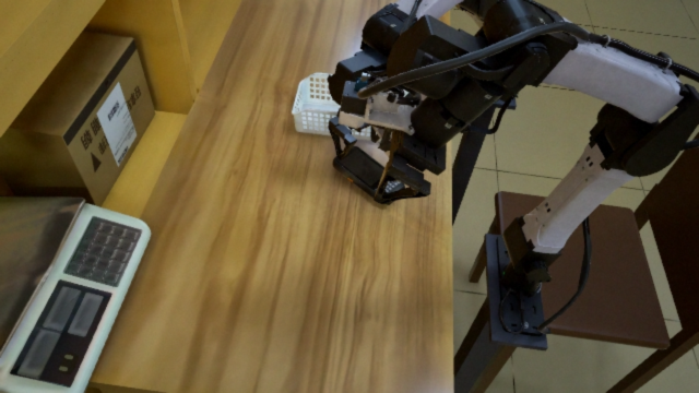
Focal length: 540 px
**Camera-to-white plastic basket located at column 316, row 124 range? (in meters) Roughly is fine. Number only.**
1.20

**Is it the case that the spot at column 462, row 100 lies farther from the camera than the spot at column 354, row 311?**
no

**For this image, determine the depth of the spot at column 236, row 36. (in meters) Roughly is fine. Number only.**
1.40

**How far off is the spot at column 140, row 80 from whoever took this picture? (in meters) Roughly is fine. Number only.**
1.16

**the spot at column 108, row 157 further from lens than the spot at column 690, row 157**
no

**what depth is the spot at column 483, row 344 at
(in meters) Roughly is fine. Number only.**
1.10

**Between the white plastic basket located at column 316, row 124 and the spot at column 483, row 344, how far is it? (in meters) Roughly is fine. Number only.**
0.59

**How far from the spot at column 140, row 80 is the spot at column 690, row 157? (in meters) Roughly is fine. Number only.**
1.29

